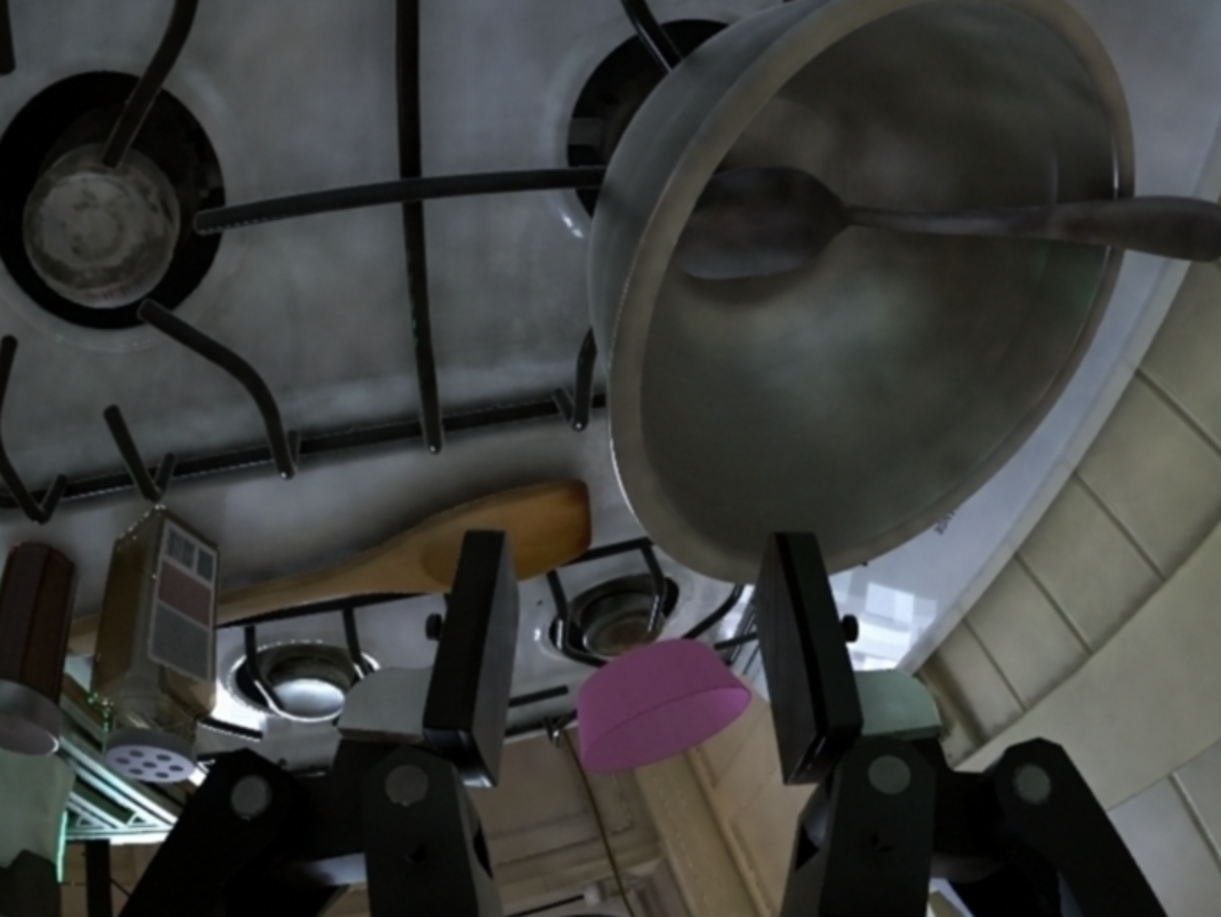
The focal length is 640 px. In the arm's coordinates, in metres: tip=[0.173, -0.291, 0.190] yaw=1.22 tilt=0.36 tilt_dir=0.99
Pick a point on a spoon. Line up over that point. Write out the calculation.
Spoon: pixel (757, 224)
Going straight down, the gripper lands at: (470, 198)
Offset right in the image: about 0.084 m
Offset up in the image: about 0.003 m
Image right, in the arm's axes = (cos(yaw), sin(yaw)) = (cos(1.22), sin(1.22)) = (0.344, 0.939)
Image up, in the arm's axes = (-sin(yaw), cos(yaw)) = (-0.939, 0.344)
Move = offset right * image right + offset up * image up = 0.084 * (0.344, 0.939) + 0.003 * (-0.939, 0.344) = (0.026, 0.080) m
Target = tip + move = (0.173, -0.291) + (0.026, 0.080) = (0.199, -0.211) m
Distance to move = sqrt(0.026^2 + 0.080^2) = 0.084 m
Lined up to begin with (within 0.02 m)? 0.084 >= 0.02, so no
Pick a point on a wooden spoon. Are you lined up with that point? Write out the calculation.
Wooden spoon: pixel (525, 513)
Going straight down, the gripper lands at: (470, 198)
Offset right in the image: about -0.001 m
Offset up in the image: about -0.134 m
Image right, in the arm's axes = (cos(yaw), sin(yaw)) = (cos(1.22), sin(1.22)) = (0.344, 0.939)
Image up, in the arm's axes = (-sin(yaw), cos(yaw)) = (-0.939, 0.344)
Move = offset right * image right + offset up * image up = -0.001 * (0.344, 0.939) + (-0.134) * (-0.939, 0.344) = (0.125, -0.047) m
Target = tip + move = (0.173, -0.291) + (0.125, -0.047) = (0.298, -0.338) m
Distance to move = sqrt(0.125^2 + (-0.047)^2) = 0.134 m
Lined up (within 0.02 m)? 0.134 >= 0.02, so no
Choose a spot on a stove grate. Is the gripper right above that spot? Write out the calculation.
Stove grate: pixel (294, 206)
Going straight down, the gripper lands at: (470, 198)
Offset right in the image: about -0.057 m
Offset up in the image: about 0.029 m
Image right, in the arm's axes = (cos(yaw), sin(yaw)) = (cos(1.22), sin(1.22)) = (0.344, 0.939)
Image up, in the arm's axes = (-sin(yaw), cos(yaw)) = (-0.939, 0.344)
Move = offset right * image right + offset up * image up = -0.057 * (0.344, 0.939) + 0.029 * (-0.939, 0.344) = (-0.047, -0.044) m
Target = tip + move = (0.173, -0.291) + (-0.047, -0.044) = (0.126, -0.335) m
Distance to move = sqrt((-0.047)^2 + (-0.044)^2) = 0.064 m
Lined up (within 0.02 m)? 0.064 >= 0.02, so no
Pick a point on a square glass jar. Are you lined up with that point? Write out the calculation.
Square glass jar: pixel (155, 689)
Going straight down, the gripper lands at: (470, 198)
Offset right in the image: about -0.158 m
Offset up in the image: about -0.096 m
Image right, in the arm's axes = (cos(yaw), sin(yaw)) = (cos(1.22), sin(1.22)) = (0.344, 0.939)
Image up, in the arm's axes = (-sin(yaw), cos(yaw)) = (-0.939, 0.344)
Move = offset right * image right + offset up * image up = -0.158 * (0.344, 0.939) + (-0.096) * (-0.939, 0.344) = (0.036, -0.181) m
Target = tip + move = (0.173, -0.291) + (0.036, -0.181) = (0.209, -0.472) m
Distance to move = sqrt(0.036^2 + (-0.181)^2) = 0.185 m
Lined up (within 0.02 m)? 0.185 >= 0.02, so no
